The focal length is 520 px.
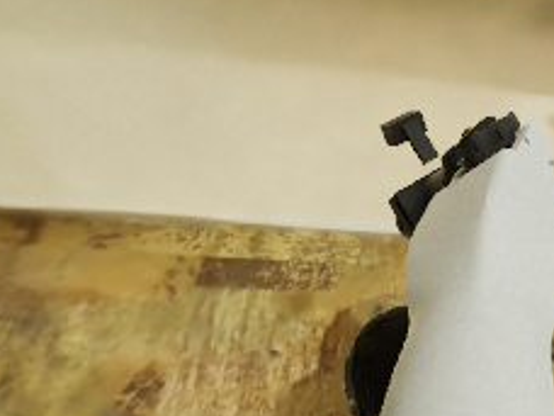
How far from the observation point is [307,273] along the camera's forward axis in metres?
1.355

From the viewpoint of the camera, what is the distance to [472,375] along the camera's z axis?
25.9 centimetres

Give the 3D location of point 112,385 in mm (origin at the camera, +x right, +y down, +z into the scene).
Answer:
(-291, 360, 1285)

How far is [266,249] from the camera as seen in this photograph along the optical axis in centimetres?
140.9

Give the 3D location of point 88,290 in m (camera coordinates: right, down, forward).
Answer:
(-0.370, 0.181, 1.416)

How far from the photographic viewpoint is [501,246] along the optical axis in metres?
0.306

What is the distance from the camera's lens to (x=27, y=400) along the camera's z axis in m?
1.299

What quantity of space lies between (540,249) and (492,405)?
12.3 centimetres

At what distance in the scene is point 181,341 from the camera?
1.313 meters

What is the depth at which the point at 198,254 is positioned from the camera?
142.9 centimetres

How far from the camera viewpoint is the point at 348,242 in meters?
1.386

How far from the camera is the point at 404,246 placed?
4.442 feet

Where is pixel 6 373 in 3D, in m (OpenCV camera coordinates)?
(-0.484, 0.326, 1.338)

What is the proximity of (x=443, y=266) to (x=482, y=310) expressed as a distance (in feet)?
0.157
